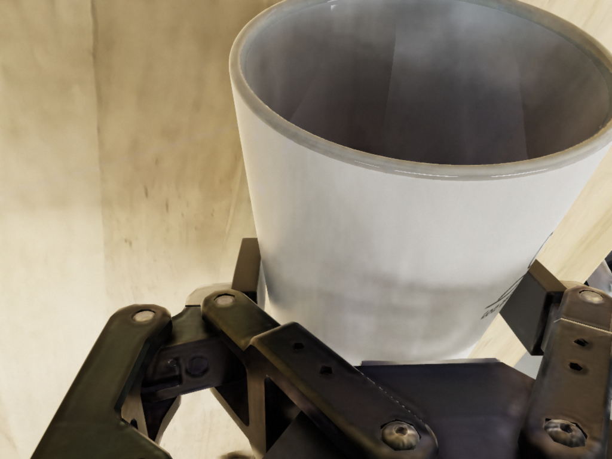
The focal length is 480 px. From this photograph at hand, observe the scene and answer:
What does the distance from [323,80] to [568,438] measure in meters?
0.109

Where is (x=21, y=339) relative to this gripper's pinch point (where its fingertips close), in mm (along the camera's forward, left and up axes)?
(42, 152, -42)

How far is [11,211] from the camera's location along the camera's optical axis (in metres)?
0.172

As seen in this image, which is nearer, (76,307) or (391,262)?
(391,262)

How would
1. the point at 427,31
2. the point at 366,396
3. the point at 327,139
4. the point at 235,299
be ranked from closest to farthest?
the point at 366,396 → the point at 235,299 → the point at 427,31 → the point at 327,139

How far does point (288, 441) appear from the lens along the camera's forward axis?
0.081m

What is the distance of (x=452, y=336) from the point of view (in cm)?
12.0

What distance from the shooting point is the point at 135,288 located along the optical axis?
22.0cm

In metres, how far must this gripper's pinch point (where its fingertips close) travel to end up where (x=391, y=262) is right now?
0.079

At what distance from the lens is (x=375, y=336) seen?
0.118 metres

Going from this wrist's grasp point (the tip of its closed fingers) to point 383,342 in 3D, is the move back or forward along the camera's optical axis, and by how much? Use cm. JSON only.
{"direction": "back", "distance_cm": 5.4}

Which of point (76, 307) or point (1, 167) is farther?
point (76, 307)

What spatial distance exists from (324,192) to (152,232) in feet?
0.439

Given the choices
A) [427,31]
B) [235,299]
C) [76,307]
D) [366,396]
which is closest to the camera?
[366,396]

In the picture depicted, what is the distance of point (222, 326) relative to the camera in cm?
10.8

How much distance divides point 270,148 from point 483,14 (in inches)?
3.16

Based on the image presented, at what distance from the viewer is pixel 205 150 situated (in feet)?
0.607

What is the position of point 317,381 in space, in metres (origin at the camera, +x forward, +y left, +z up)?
(0.084, -0.002, -0.027)

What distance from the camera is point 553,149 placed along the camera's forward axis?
118 mm

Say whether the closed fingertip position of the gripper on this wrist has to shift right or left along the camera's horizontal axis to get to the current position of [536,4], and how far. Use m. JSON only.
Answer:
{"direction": "right", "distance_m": 0.071}

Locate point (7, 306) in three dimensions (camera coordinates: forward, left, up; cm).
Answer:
(20.0, 12.5, -3.2)

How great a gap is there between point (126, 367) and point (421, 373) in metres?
0.059

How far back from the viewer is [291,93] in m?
0.136

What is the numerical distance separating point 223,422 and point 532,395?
0.959ft

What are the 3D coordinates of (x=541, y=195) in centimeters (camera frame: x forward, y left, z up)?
(8.4, -4.1, 0.6)
